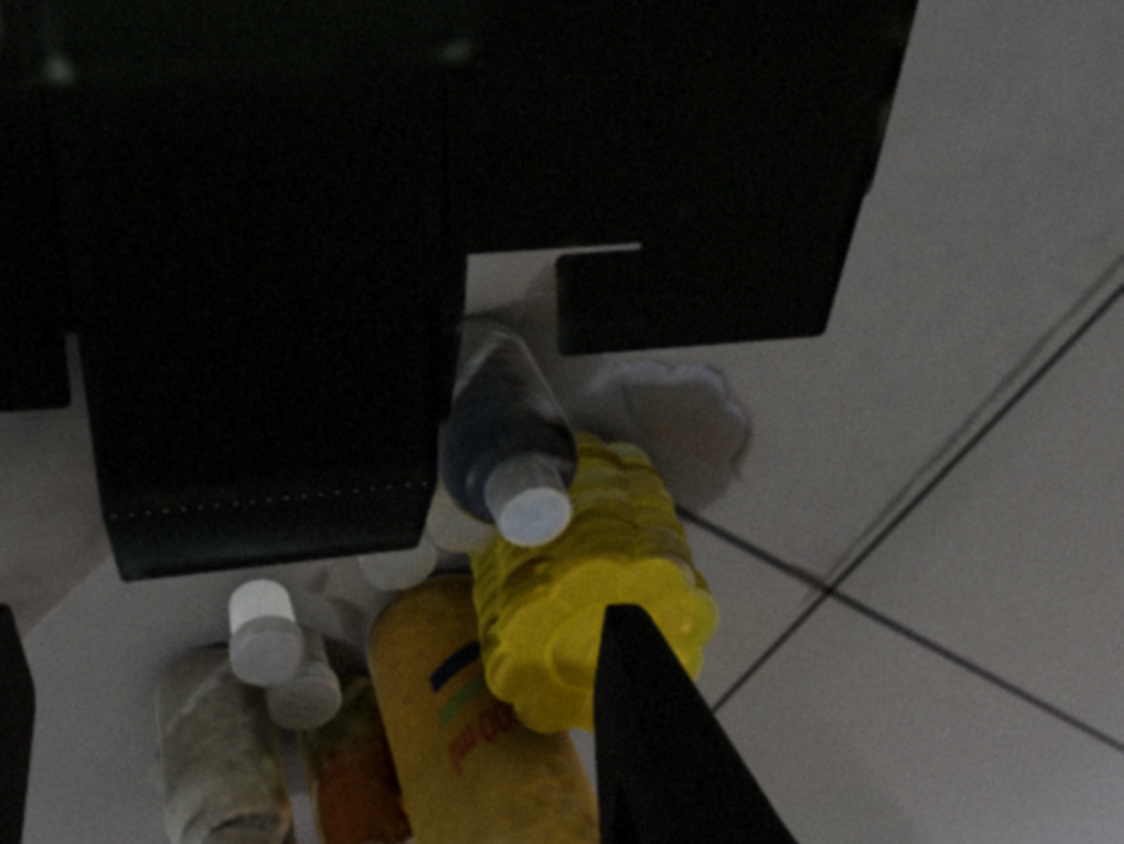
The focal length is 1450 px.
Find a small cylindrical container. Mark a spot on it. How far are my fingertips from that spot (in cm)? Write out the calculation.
Where the fingertips would meet: at (311, 646), depth ≈ 12.9 cm
Small cylindrical container: at (275, 657), depth ≈ 55.9 cm
Forward = object depth - fingertip depth = 55.9 - 12.9 = 43.0 cm
Right of the fingertips ≈ -4.4 cm
Down from the fingertips ≈ 5.5 cm
Straight-line distance = sqrt(forward^2 + right^2 + down^2) = sqrt(43.0^2 + (-4.4)^2 + 5.5^2) = 43.6 cm
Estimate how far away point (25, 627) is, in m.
0.19
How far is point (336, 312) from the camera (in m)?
0.13
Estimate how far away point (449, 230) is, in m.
0.13
